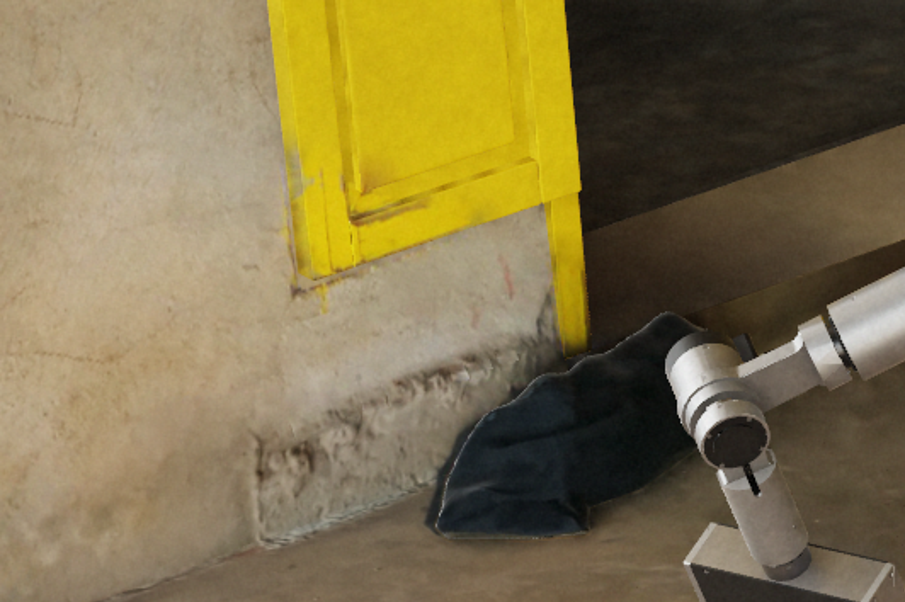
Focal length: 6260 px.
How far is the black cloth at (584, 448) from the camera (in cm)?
547.2
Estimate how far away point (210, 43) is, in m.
4.949
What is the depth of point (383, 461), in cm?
516.0
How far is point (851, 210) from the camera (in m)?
5.510
